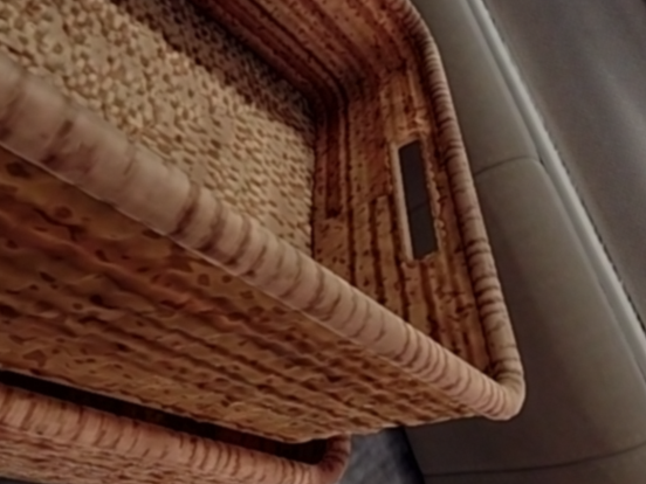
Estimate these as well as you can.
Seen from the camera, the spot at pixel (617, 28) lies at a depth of 46.5 cm.
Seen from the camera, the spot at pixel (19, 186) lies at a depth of 10.6 cm.
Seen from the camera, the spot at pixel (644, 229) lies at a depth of 43.0 cm.
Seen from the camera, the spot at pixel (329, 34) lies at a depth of 38.4 cm.
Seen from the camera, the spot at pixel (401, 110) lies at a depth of 36.4 cm.
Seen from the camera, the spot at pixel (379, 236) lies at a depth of 31.7 cm.
